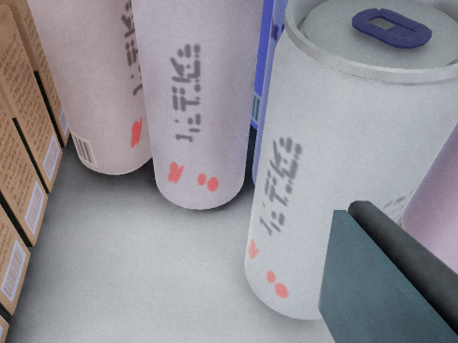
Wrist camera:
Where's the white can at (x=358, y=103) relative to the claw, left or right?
right
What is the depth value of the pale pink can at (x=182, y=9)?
5.9 inches
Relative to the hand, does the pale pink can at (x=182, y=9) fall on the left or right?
right
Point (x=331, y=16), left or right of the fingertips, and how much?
2.0 inches right
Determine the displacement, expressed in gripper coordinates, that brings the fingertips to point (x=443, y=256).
4.7 inches right, 2.1 inches down, 3.3 inches forward
